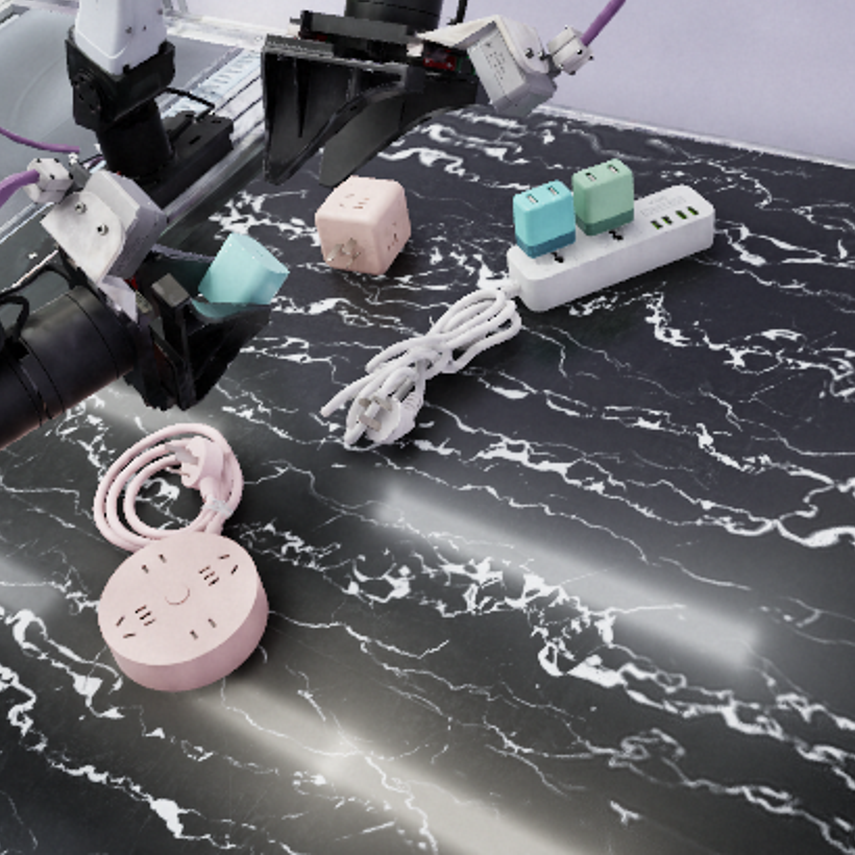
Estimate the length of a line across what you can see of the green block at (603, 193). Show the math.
True span ≈ 5.3 cm
Edge pixels: (603, 162), (603, 233)
Apparent span = 233 − 162 = 71 px
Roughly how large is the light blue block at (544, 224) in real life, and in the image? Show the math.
True span ≈ 5.1 cm
Edge pixels: (541, 186), (548, 254)
Apparent span = √((548 − 541)² + (254 − 186)²) = 68 px
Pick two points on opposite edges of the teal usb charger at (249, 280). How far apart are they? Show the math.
True span ≈ 4.3 cm
Edge pixels: (214, 260), (273, 295)
Apparent span = √((273 − 214)² + (295 − 260)²) = 69 px
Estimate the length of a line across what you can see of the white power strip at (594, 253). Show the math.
True span ≈ 17.0 cm
Edge pixels: (505, 288), (712, 209)
Apparent span = √((712 − 505)² + (288 − 209)²) = 222 px
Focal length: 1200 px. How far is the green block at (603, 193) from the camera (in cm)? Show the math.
Distance = focal length × true span / apparent span = 1200 × 5.3 / 71 = 89.6 cm
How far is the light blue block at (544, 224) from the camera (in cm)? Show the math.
Distance = focal length × true span / apparent span = 1200 × 5.1 / 68 = 90.0 cm
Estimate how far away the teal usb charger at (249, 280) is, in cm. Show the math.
Distance = focal length × true span / apparent span = 1200 × 4.3 / 69 = 74.8 cm
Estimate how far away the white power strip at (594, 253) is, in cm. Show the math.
Distance = focal length × true span / apparent span = 1200 × 17.0 / 222 = 91.9 cm
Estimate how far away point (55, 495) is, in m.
0.86
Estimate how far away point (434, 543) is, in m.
0.77
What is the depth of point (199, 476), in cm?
81.4
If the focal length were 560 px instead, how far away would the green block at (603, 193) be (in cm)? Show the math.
Distance = focal length × true span / apparent span = 560 × 5.3 / 71 = 41.8 cm
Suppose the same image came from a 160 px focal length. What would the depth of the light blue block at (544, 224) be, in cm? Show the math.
Distance = focal length × true span / apparent span = 160 × 5.1 / 68 = 12.0 cm
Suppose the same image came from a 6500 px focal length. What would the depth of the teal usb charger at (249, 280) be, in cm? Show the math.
Distance = focal length × true span / apparent span = 6500 × 4.3 / 69 = 405.1 cm
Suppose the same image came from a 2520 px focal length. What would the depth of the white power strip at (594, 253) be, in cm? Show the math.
Distance = focal length × true span / apparent span = 2520 × 17.0 / 222 = 193.0 cm
